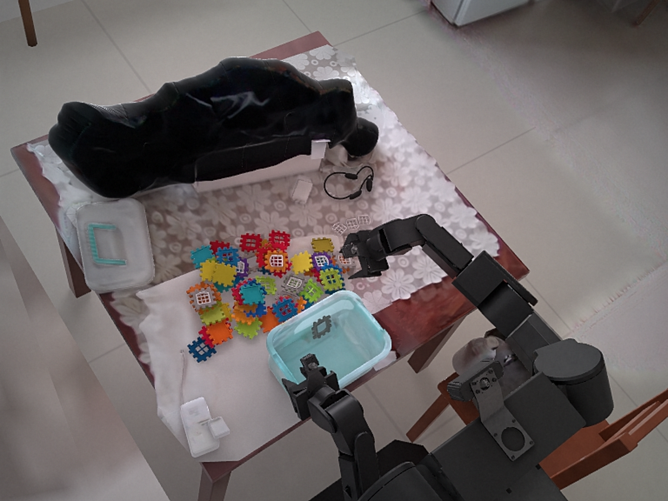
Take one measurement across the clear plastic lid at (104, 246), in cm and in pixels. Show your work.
Real span ≈ 16.4 cm
Opposite edges: (80, 250), (149, 239)
Span in pixels = √((149 − 80)² + (250 − 239)²) = 70 px
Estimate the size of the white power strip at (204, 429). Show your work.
Real span ≈ 11.7 cm
Opposite edges: (193, 400), (213, 450)
Span in pixels = √((213 − 193)² + (450 − 400)²) = 54 px
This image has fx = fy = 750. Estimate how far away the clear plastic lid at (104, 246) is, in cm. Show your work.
Depth = focal length × real span / span in pixels = 750 × 16.4 / 70 = 175.7 cm
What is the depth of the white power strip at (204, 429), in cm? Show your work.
Depth = focal length × real span / span in pixels = 750 × 11.7 / 54 = 162.5 cm
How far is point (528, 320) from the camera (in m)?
1.505
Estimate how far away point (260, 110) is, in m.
1.846
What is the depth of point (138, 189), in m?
1.856
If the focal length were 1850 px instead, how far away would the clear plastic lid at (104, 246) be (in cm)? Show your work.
Depth = focal length × real span / span in pixels = 1850 × 16.4 / 70 = 433.4 cm
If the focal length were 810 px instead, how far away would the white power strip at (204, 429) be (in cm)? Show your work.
Depth = focal length × real span / span in pixels = 810 × 11.7 / 54 = 175.5 cm
